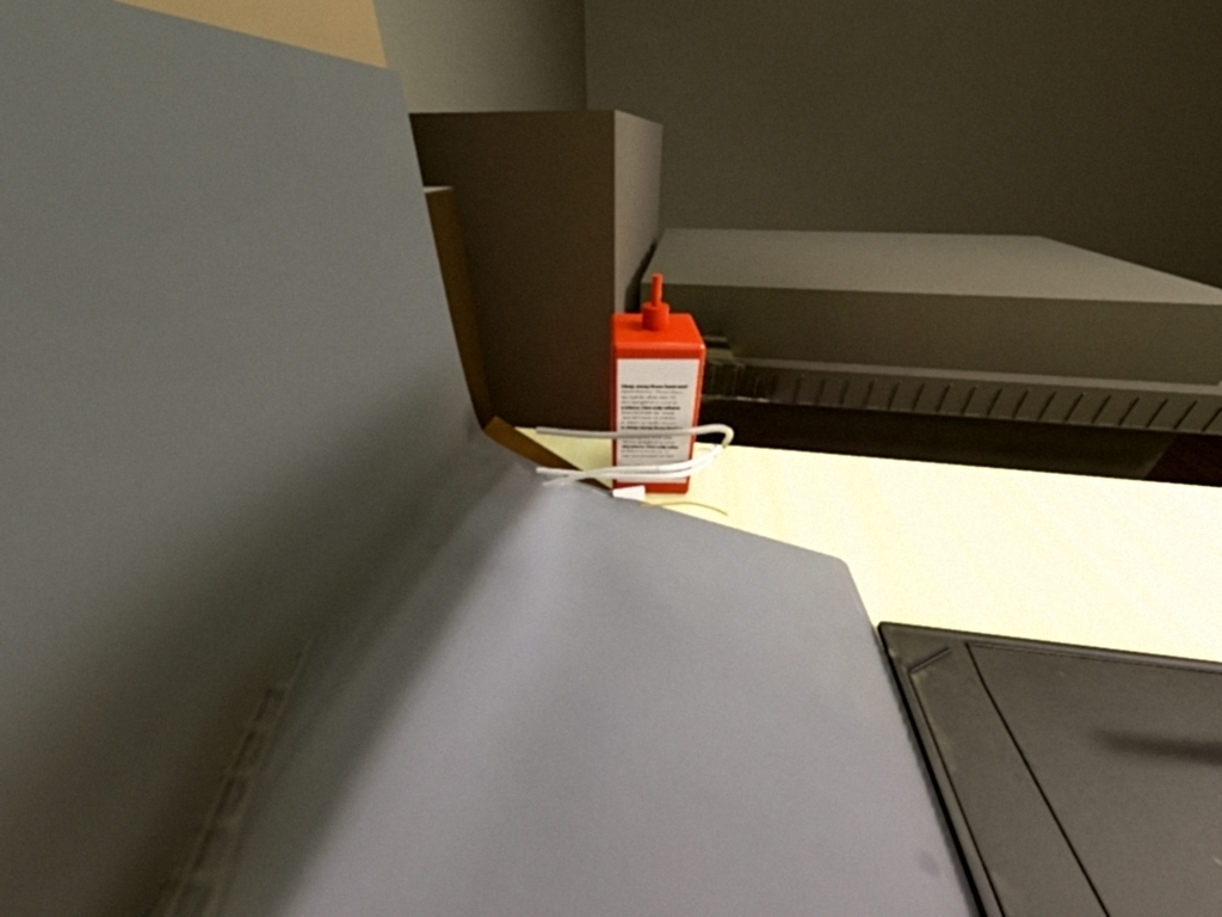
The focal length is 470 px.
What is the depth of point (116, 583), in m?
0.141
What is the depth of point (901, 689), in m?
0.237
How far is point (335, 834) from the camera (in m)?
0.181
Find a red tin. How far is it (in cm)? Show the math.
Position in the image: (647, 380)
Opposite edges: (611, 353), (705, 353)
Apparent span = 705 − 611 = 94 px
Actual span ≈ 6.2 cm
Depth = focal length × actual span / apparent span = 470 × 6.2 / 94 = 31.0 cm
